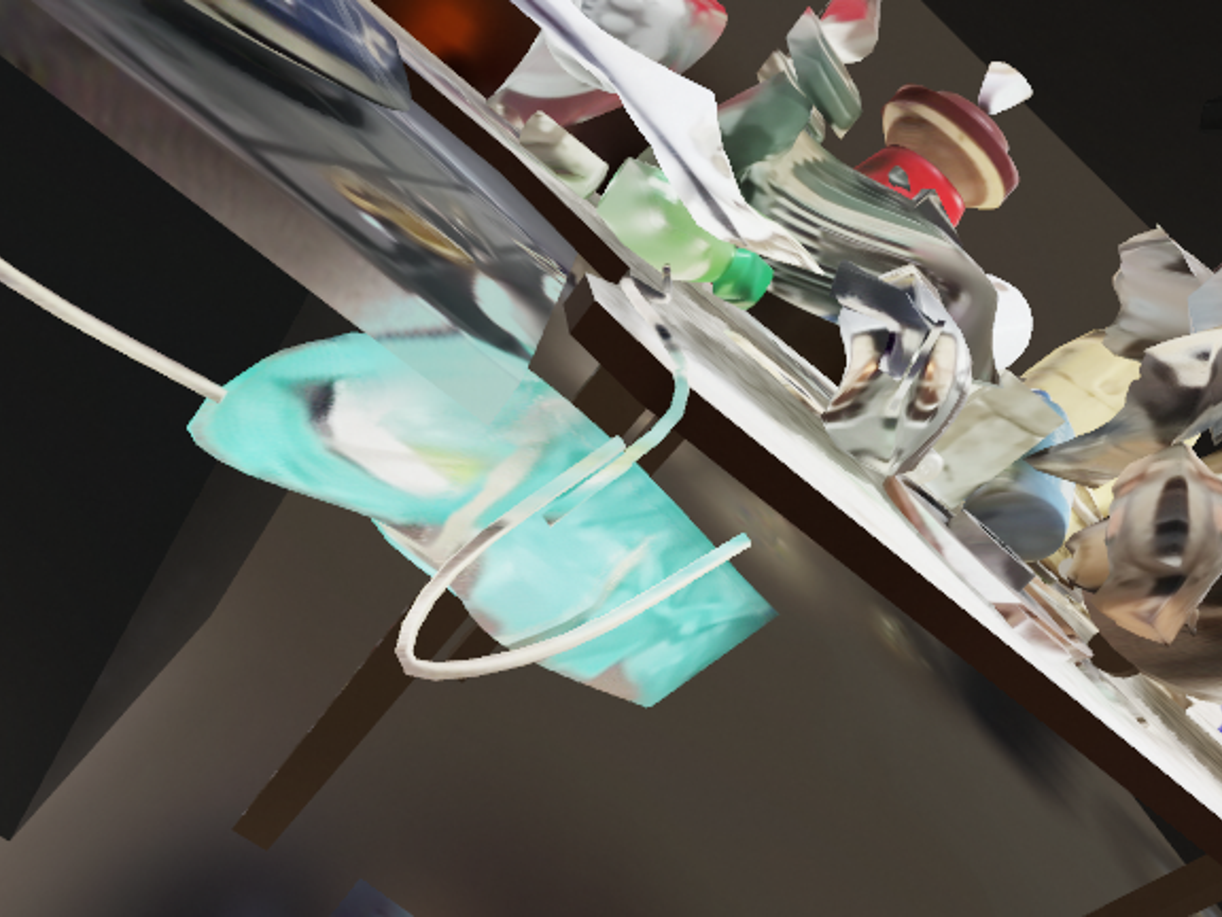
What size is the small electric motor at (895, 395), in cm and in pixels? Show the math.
Real size ~ 10.5 cm
Edges: (890, 475), (905, 265)
Size in pixels = sqrt((905 - 890)**2 + (475 - 265)**2) = 211 px
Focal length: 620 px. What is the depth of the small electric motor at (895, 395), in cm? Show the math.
Depth = focal length * real size / size in pixels = 620 * 10.5 / 211 = 30.9 cm
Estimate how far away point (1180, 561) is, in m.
0.30
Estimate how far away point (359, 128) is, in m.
0.32
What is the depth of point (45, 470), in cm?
40.9
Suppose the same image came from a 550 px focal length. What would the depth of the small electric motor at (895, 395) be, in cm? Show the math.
Depth = focal length * real size / size in pixels = 550 * 10.5 / 211 = 27.4 cm
